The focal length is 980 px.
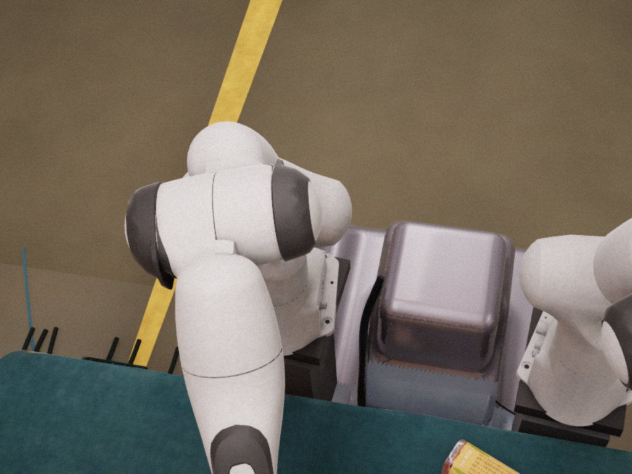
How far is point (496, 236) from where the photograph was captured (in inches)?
69.48

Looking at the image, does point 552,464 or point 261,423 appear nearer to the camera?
point 261,423

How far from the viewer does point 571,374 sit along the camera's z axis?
4.826 ft

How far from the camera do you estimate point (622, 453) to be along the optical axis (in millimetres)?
1554

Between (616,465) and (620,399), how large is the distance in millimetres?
104

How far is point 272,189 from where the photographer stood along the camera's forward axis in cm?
104.7

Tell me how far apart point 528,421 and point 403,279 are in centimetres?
32.1

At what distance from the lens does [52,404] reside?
5.410 feet

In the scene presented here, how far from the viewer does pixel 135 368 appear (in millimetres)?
1680

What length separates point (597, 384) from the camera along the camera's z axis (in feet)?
4.836

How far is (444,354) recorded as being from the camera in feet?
5.807

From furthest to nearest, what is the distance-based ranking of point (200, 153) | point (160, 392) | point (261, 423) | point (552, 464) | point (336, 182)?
1. point (160, 392)
2. point (552, 464)
3. point (336, 182)
4. point (200, 153)
5. point (261, 423)

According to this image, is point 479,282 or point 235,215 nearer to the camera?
point 235,215

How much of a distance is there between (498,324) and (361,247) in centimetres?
51.2

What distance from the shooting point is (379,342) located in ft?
5.928

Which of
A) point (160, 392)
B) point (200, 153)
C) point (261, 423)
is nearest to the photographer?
point (261, 423)

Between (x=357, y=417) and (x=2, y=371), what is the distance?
617mm

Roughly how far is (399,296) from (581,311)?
450 mm

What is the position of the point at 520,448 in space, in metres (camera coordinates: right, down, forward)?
(0.327, 0.338, 1.567)

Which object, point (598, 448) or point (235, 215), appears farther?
point (598, 448)

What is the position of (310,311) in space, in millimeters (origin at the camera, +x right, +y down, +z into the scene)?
(-10, 122, 1606)

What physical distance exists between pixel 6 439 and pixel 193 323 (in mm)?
767

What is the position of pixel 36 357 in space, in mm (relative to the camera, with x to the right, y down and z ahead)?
(-485, 208, 1701)
